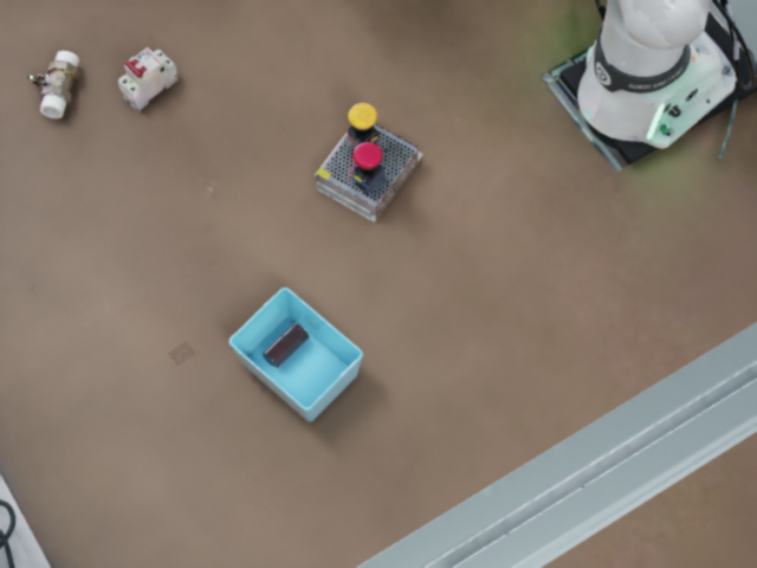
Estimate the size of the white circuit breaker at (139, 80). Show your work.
Actual size ≈ 8.2 cm
Edges: (123, 93), (168, 58)
Size in pixels = √((168 − 123)² + (93 − 58)²) = 57 px
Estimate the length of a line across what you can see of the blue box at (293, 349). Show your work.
Actual size ≈ 14.9 cm
Edges: (254, 315), (340, 391)
Size in pixels = √((340 − 254)² + (391 − 315)²) = 115 px
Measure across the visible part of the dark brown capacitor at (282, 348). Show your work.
Actual size ≈ 6.5 cm
Edges: (268, 363), (303, 327)
Size in pixels = √((303 − 268)² + (363 − 327)²) = 50 px
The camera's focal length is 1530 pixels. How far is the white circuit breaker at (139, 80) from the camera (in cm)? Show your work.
Distance from the camera = focal length × actual size ÷ size in pixels = 1530 × 8.2 ÷ 57 = 220.1 cm
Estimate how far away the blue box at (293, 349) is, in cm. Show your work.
Distance from the camera = focal length × actual size ÷ size in pixels = 1530 × 14.9 ÷ 115 = 198.2 cm
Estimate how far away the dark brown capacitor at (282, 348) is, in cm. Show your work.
Distance from the camera = focal length × actual size ÷ size in pixels = 1530 × 6.5 ÷ 50 = 198.9 cm
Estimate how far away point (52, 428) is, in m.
1.997
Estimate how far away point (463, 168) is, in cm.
214.8
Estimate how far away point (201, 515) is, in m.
1.945
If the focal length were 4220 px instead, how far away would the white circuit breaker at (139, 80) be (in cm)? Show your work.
Distance from the camera = focal length × actual size ÷ size in pixels = 4220 × 8.2 ÷ 57 = 607.1 cm
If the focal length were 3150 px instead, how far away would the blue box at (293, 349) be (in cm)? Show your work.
Distance from the camera = focal length × actual size ÷ size in pixels = 3150 × 14.9 ÷ 115 = 408.1 cm
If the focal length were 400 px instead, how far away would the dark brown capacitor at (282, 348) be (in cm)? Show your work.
Distance from the camera = focal length × actual size ÷ size in pixels = 400 × 6.5 ÷ 50 = 52.0 cm
